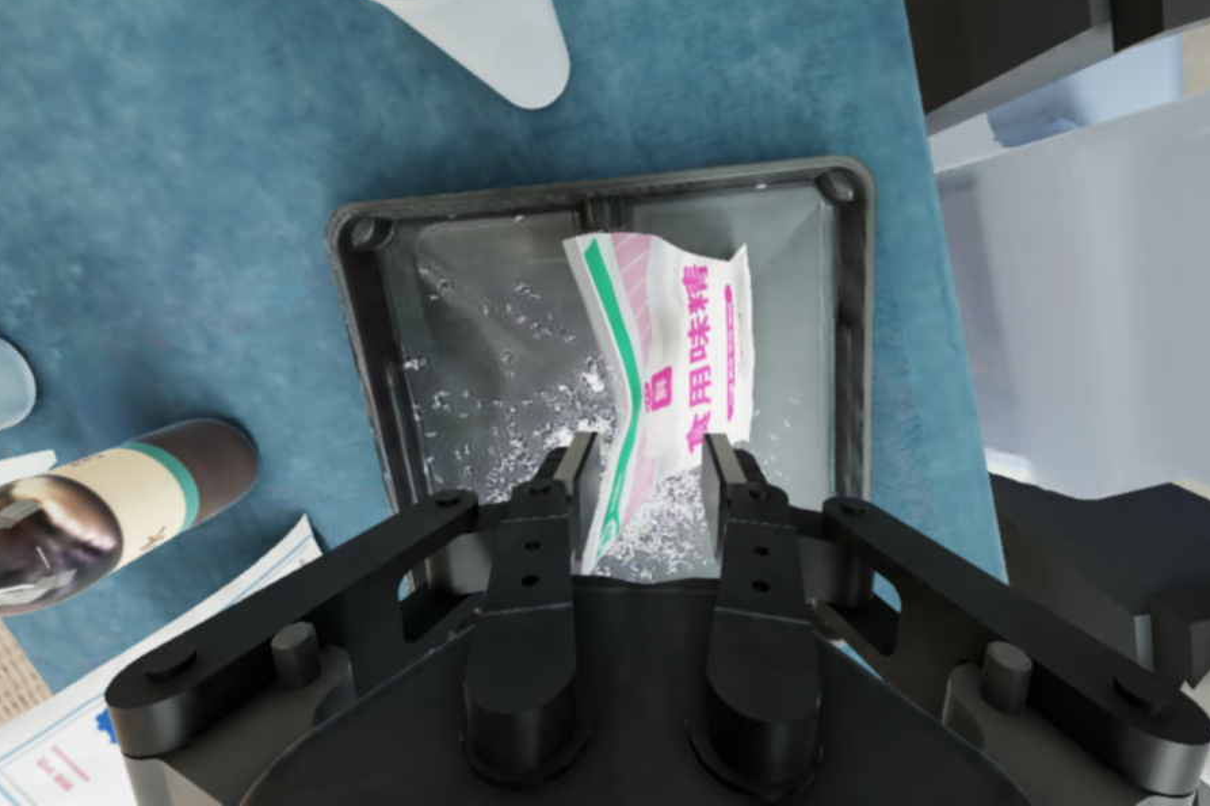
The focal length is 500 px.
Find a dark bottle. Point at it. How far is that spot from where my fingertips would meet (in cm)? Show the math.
Where the fingertips would meet: at (650, 470), depth ≈ 15.0 cm
Dark bottle: at (83, 531), depth ≈ 22.4 cm
Forward = object depth - fingertip depth = 22.4 - 15.0 = 7.4 cm
Right of the fingertips ≈ -25.5 cm
Down from the fingertips ≈ 4.2 cm
Distance = √(forward² + right² + down²) = √(7.4² + (-25.5)² + 4.2²) = 26.9 cm
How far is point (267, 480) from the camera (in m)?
0.33
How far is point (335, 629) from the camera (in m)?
0.08
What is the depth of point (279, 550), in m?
0.31
